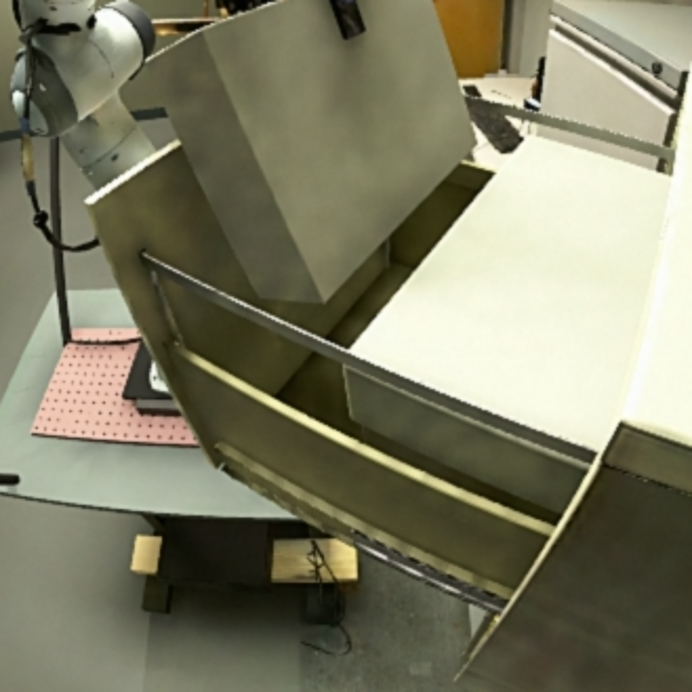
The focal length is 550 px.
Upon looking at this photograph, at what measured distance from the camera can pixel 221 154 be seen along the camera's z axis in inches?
11.25

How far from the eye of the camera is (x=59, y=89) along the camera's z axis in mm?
527

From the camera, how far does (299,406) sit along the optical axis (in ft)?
1.809

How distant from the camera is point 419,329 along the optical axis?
0.298m

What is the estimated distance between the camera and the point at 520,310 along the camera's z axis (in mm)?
301

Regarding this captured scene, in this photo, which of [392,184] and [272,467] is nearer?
[392,184]

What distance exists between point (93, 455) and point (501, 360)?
0.989 metres

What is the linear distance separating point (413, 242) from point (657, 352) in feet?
1.636

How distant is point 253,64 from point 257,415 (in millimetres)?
222

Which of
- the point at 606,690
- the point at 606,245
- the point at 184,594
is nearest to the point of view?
the point at 606,245

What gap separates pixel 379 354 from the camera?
289 mm

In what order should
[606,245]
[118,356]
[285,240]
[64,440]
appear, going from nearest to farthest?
[285,240] → [606,245] → [64,440] → [118,356]

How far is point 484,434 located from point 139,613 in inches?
71.78

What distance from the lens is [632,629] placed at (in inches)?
10.04

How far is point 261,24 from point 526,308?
0.220 meters

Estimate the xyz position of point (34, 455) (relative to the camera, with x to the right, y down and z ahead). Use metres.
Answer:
(-0.664, 0.253, 1.035)

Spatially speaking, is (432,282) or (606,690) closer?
(432,282)

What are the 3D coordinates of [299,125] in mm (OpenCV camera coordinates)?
(-28, -123, 291)

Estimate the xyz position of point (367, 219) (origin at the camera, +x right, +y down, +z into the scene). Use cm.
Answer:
(1.3, -8.1, 34.4)

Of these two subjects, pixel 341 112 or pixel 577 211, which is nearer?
pixel 341 112

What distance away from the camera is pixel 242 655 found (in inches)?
61.16

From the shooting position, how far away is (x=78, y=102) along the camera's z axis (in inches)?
21.96

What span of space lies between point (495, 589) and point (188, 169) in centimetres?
36.1
